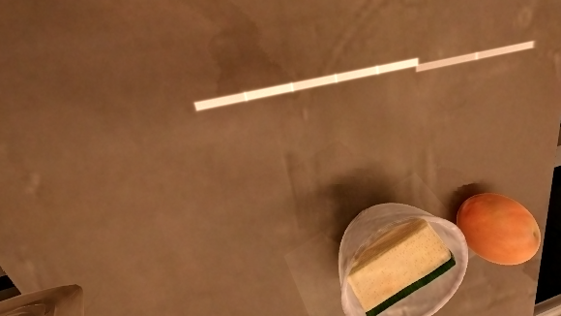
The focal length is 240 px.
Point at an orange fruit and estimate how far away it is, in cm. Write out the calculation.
Position in the image: (499, 221)
Edge pixels: (483, 258), (513, 199)
Size in the image = sqrt((513 - 483)**2 + (258 - 199)**2) = 66 px
Physical size ~ 7.2 cm
Distance from the camera = focal length * physical size / size in the image = 240 * 7.2 / 66 = 26.2 cm
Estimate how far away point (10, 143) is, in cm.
18.8
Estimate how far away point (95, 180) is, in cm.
20.8
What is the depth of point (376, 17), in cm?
22.0
